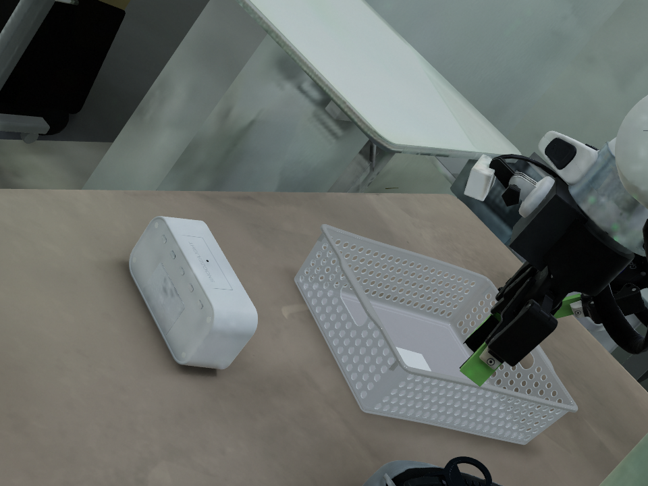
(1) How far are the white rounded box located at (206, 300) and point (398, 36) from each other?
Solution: About 157 cm.
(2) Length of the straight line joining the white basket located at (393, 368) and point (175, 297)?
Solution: About 23 cm.
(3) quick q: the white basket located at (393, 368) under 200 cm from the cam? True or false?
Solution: True.
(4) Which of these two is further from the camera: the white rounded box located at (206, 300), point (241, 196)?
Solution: Point (241, 196).
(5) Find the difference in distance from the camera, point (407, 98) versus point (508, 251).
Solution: About 30 cm.
